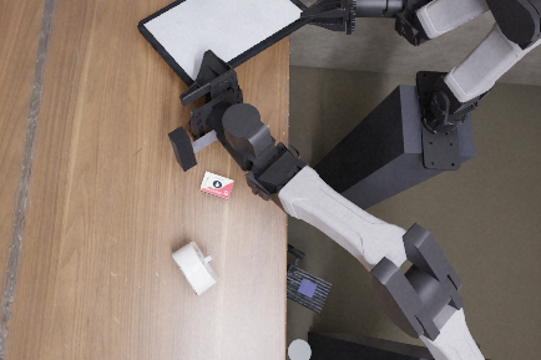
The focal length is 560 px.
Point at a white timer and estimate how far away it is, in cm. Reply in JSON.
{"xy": [195, 268], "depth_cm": 89.3}
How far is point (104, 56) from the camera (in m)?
1.092
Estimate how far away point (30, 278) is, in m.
0.951
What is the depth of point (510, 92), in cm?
210.4
